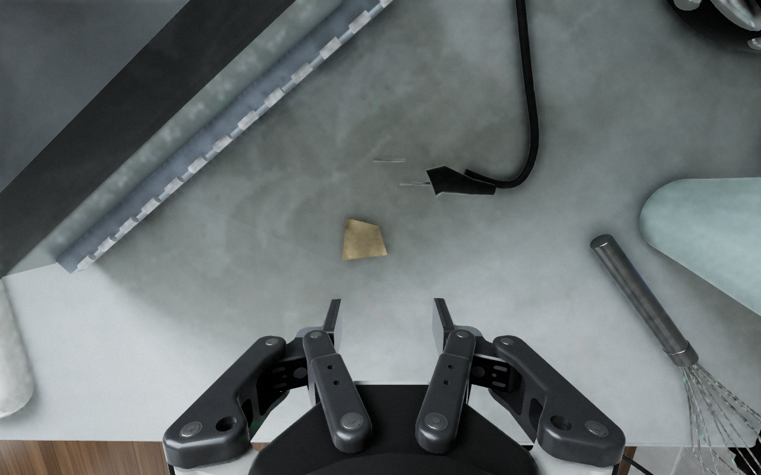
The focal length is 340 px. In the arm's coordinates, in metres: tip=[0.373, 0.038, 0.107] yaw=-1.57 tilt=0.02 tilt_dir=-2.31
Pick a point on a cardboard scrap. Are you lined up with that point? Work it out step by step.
Cardboard scrap: at (359, 234)
Going straight down, the gripper lands at: (384, 266)
Error right in the image ≈ -0.020 m
Error up in the image ≈ 0.027 m
Image right, in the arm's axes = (cos(yaw), sin(yaw)) = (cos(-1.57), sin(-1.57)) = (0.001, -1.000)
Image up, in the arm's axes = (-sin(yaw), cos(yaw)) = (1.000, 0.001)
Move = error right * image right + error up * image up = -0.020 * (0.001, -1.000) + 0.027 * (1.000, 0.001) = (0.027, 0.020) m
New position = tip + move = (0.373, 0.038) + (0.027, 0.020) = (0.400, 0.058) m
Length of the move = sqrt(0.027^2 + 0.020^2) = 0.034 m
Lined up (within 0.02 m)? 0.034 >= 0.02, so no
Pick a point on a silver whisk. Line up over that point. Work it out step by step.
Silver whisk: at (647, 310)
Going straight down, the gripper lands at: (384, 266)
Error right in the image ≈ 0.203 m
Error up in the image ≈ -0.028 m
Image right, in the arm's axes = (cos(yaw), sin(yaw)) = (cos(-1.57), sin(-1.57)) = (0.001, -1.000)
Image up, in the arm's axes = (-sin(yaw), cos(yaw)) = (1.000, 0.001)
Move = error right * image right + error up * image up = 0.203 * (0.001, -1.000) + (-0.028) * (1.000, 0.001) = (-0.028, -0.203) m
New position = tip + move = (0.373, 0.038) + (-0.028, -0.203) = (0.345, -0.165) m
Length of the move = sqrt((-0.028)^2 + (-0.203)^2) = 0.205 m
Lined up before moving (within 0.02 m)? 0.205 >= 0.02, so no
